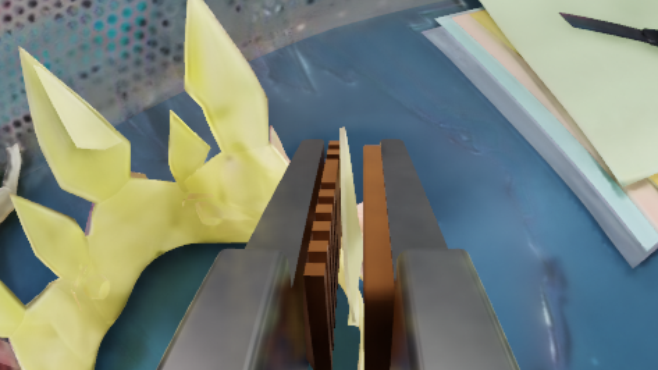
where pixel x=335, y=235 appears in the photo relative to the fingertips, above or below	below
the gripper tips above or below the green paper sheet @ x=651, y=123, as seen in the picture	below
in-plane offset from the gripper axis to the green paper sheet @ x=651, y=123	right by 18.8cm, down by 3.4cm
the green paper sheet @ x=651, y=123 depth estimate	22.6cm
